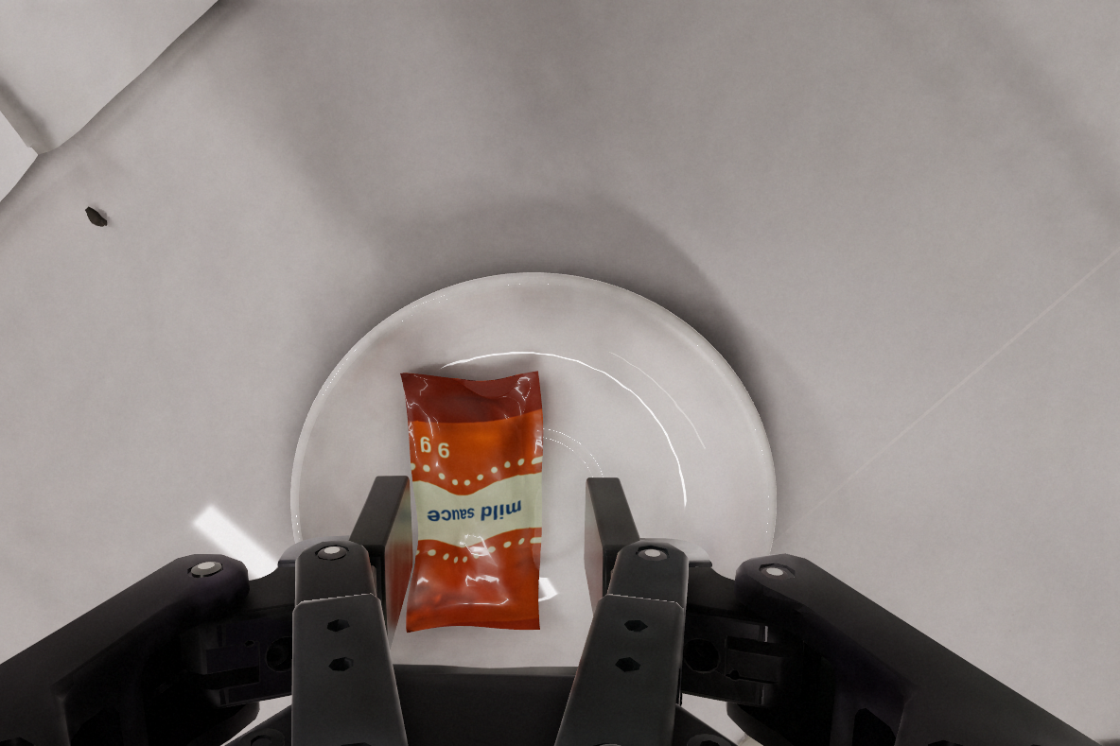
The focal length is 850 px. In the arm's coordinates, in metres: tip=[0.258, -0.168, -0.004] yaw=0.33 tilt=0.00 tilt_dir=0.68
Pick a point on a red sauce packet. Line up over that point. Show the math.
Red sauce packet: pixel (497, 441)
Going straight down, the gripper lands at: (501, 472)
Error right in the picture ≈ 0.000 m
Error up in the picture ≈ 0.009 m
Picture right, in the arm's axes = (cos(yaw), sin(yaw)) = (cos(0.33), sin(0.33)) = (0.946, 0.324)
Picture up, in the arm's axes = (-sin(yaw), cos(yaw)) = (-0.324, 0.946)
Move = error right × picture right + error up × picture up = 0.000 × (0.946, 0.324) + 0.009 × (-0.324, 0.946) = (-0.003, 0.009) m
Goal = tip + move = (0.258, -0.168) + (-0.003, 0.009) = (0.255, -0.159) m
Distance to move = √((-0.003)² + 0.009²) = 0.009 m
Lined up to begin with (within 0.02 m)? 0.009 < 0.02, so yes
